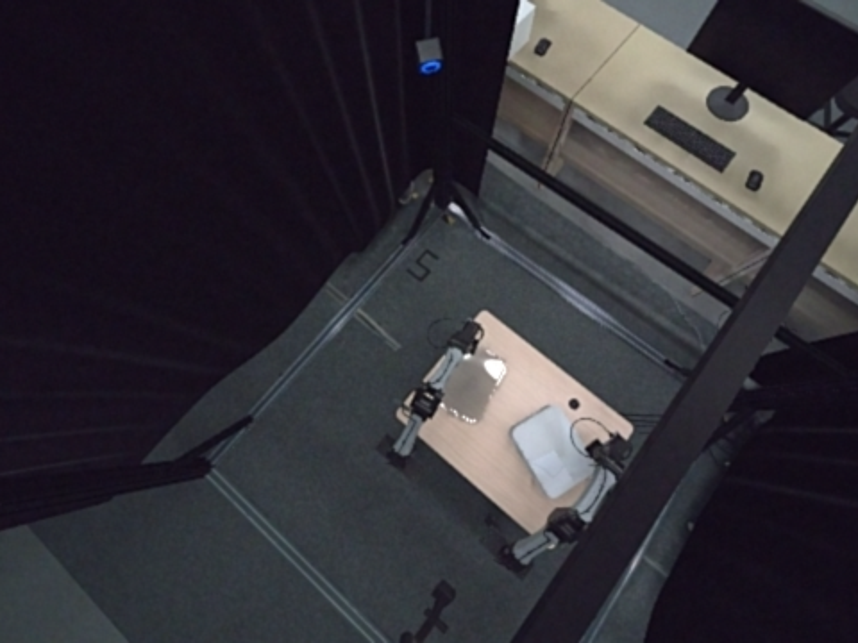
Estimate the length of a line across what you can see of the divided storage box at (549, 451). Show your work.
Physical size ≈ 23.8 cm
Edges: (525, 467), (577, 435)
Size in pixels = √((577 - 525)² + (467 - 435)²) = 61 px
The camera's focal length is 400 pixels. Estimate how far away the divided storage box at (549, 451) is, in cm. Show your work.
Depth = focal length × physical size / size in pixels = 400 × 23.8 / 61 = 156.1 cm
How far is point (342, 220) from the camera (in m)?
2.08
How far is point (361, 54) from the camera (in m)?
1.41
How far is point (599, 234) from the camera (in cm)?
255.6
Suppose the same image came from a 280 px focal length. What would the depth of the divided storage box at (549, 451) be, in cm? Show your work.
Depth = focal length × physical size / size in pixels = 280 × 23.8 / 61 = 109.2 cm
